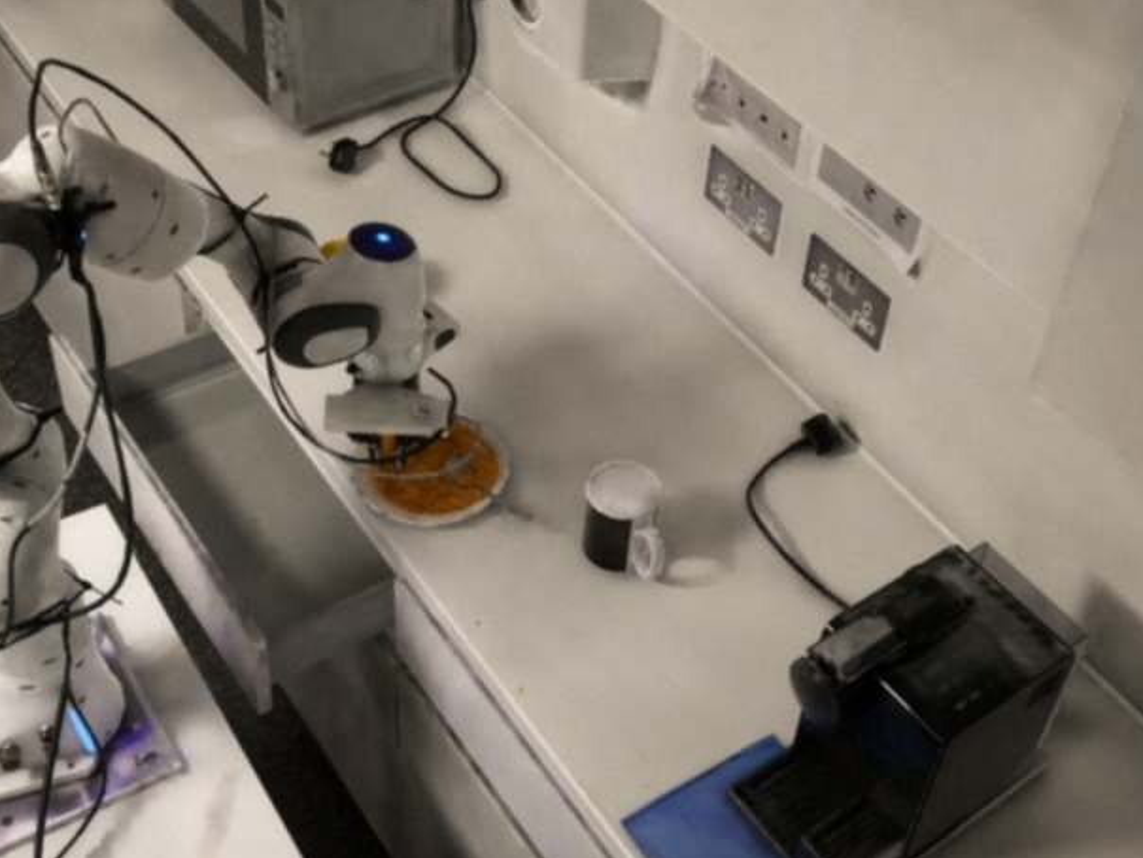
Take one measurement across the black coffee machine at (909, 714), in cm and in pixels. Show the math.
Actual size ≈ 37.8 cm
Edges: (754, 831), (1056, 605)
Size in the image = √((1056 - 754)² + (831 - 605)²) = 377 px
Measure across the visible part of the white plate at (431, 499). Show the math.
Actual size ≈ 15.4 cm
Edges: (359, 494), (490, 502)
Size in the image = √((490 - 359)² + (502 - 494)²) = 131 px
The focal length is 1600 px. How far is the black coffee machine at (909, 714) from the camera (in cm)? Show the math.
Depth = focal length × actual size / size in the image = 1600 × 37.8 / 377 = 160.4 cm
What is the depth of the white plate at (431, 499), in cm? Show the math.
Depth = focal length × actual size / size in the image = 1600 × 15.4 / 131 = 188.1 cm
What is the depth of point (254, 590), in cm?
202.8
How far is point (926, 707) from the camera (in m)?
1.470
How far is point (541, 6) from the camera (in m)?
2.041
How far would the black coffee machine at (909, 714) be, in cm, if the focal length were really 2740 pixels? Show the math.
Depth = focal length × actual size / size in the image = 2740 × 37.8 / 377 = 274.7 cm
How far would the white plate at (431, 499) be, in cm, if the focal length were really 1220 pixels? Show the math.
Depth = focal length × actual size / size in the image = 1220 × 15.4 / 131 = 143.4 cm
